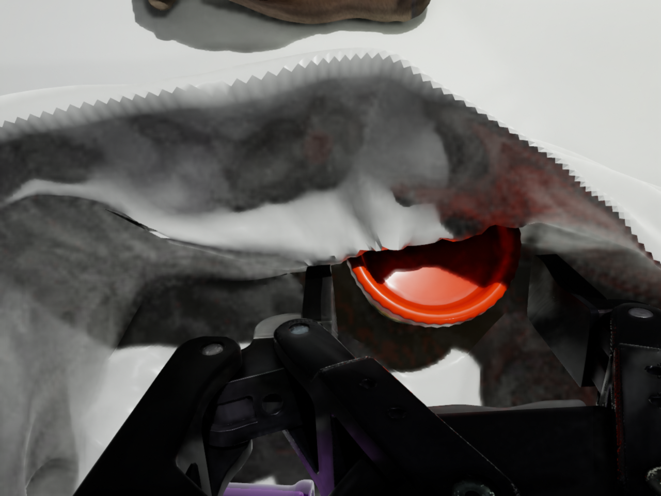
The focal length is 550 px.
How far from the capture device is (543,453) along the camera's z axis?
0.09 m

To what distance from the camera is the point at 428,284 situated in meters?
0.16

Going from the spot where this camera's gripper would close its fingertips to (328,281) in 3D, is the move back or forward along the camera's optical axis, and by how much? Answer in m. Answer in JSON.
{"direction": "back", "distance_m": 0.022}

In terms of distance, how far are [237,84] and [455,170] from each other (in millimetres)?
53

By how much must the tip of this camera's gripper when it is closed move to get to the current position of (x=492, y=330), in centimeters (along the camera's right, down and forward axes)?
(2.8, 1.9, 2.6)

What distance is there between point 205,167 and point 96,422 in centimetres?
12.2

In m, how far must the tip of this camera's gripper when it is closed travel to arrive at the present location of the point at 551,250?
0.06

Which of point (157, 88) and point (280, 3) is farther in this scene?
point (280, 3)

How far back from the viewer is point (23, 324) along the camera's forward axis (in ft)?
0.45

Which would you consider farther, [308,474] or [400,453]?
[308,474]

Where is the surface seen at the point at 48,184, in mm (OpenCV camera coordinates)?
(-57, -13, 110)

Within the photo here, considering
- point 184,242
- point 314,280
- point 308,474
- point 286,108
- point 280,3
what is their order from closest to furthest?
point 286,108
point 184,242
point 314,280
point 308,474
point 280,3

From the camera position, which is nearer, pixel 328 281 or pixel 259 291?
pixel 328 281

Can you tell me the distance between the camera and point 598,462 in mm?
82

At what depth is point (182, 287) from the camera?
20.6cm

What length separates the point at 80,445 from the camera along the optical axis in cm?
18.7

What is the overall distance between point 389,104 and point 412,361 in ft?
0.37

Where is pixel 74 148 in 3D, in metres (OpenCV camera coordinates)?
(-0.048, -0.019, 0.102)

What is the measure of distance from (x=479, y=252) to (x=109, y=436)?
0.14 metres

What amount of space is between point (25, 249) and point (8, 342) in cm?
2.4

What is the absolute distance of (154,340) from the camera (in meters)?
0.20

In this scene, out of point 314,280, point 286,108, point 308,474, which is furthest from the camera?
point 308,474

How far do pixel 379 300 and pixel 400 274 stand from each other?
13mm

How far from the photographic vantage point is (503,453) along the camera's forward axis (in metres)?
0.09

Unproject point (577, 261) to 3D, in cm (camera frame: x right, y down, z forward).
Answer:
(9.0, 0.5, 19.8)

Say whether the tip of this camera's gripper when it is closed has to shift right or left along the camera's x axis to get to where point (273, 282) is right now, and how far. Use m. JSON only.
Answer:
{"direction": "left", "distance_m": 0.051}

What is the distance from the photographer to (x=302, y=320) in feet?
0.41
